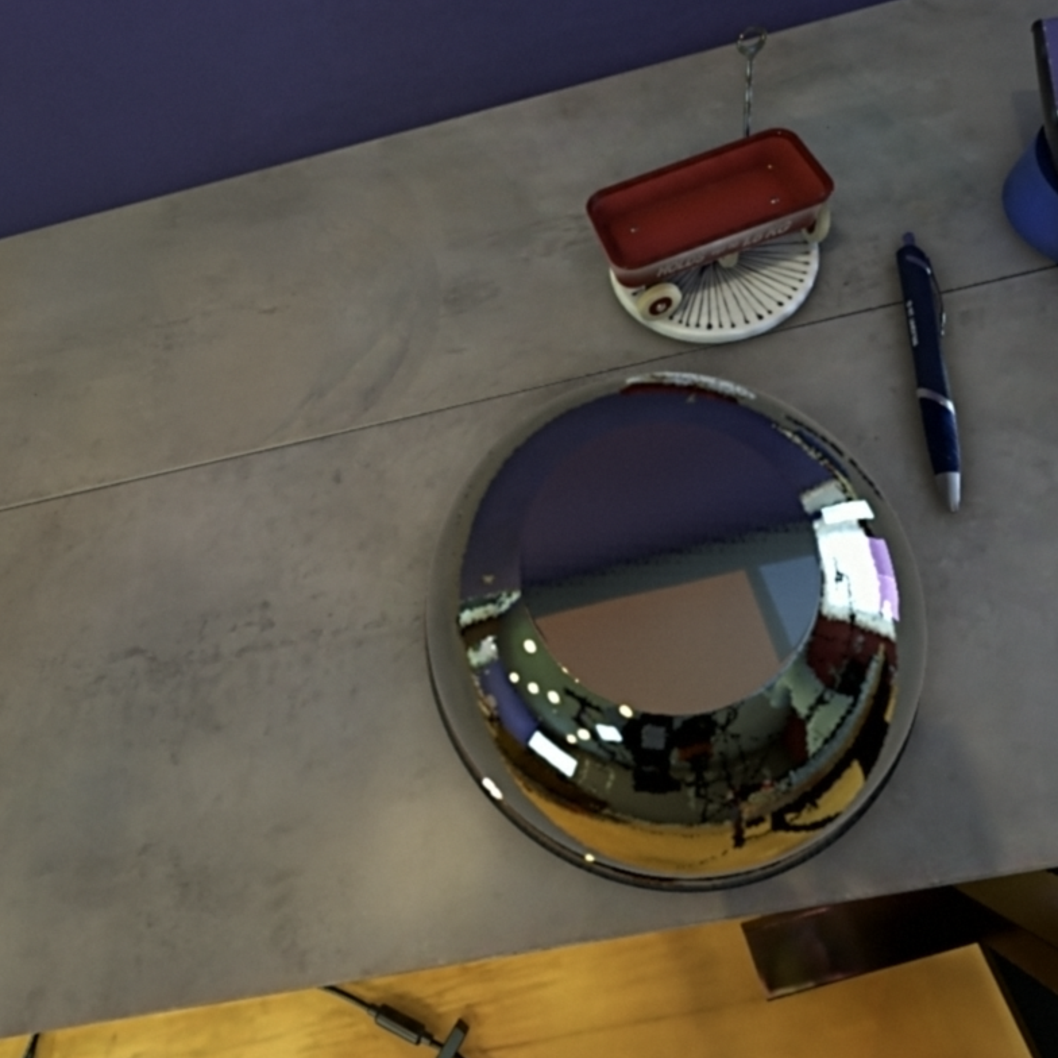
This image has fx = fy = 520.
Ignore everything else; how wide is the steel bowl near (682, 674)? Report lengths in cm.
Roughly 14.9 cm
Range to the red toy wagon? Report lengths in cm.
Roughly 25.0 cm
